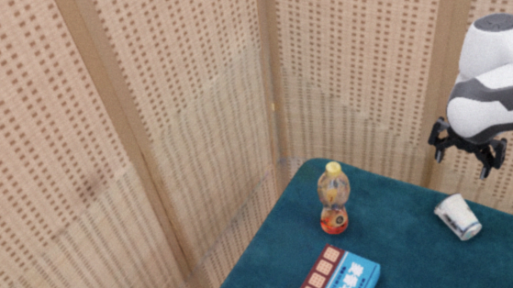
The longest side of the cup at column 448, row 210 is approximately 4 in.
